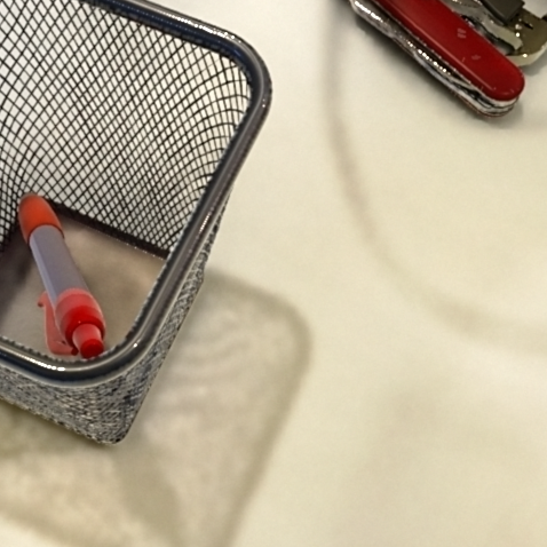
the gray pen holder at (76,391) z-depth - 23.3cm
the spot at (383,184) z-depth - 35.5cm
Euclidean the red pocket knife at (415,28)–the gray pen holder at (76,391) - 20.5cm
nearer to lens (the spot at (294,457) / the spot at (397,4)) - the spot at (294,457)
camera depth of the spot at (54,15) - 37.6cm
